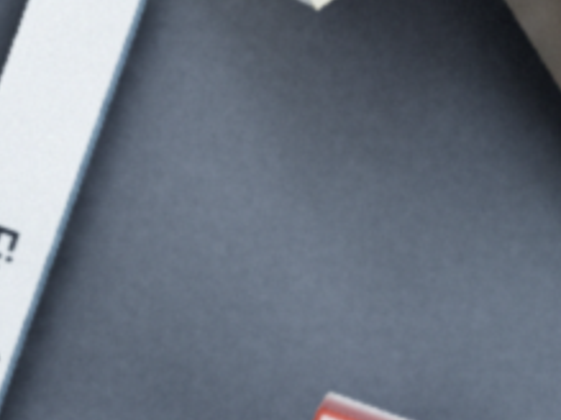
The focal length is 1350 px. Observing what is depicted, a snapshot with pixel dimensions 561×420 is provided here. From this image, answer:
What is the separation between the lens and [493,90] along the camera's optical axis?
0.30 metres

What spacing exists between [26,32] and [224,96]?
0.147 feet

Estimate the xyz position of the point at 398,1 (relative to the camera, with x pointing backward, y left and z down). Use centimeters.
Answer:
(-30.3, -2.6, -4.6)

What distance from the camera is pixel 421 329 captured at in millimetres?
298

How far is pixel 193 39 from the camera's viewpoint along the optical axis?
0.30m

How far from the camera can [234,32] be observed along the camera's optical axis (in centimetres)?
30.5

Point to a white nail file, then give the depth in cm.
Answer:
(19,188), 29.8 cm

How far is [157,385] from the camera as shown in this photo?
0.986ft

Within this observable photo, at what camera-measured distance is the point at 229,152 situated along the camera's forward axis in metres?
0.30

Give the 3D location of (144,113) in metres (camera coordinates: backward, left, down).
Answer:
(-0.305, 0.030, -0.021)

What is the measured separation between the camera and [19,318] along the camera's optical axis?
0.30m

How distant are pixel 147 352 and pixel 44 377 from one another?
24mm

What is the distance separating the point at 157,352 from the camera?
30.1cm
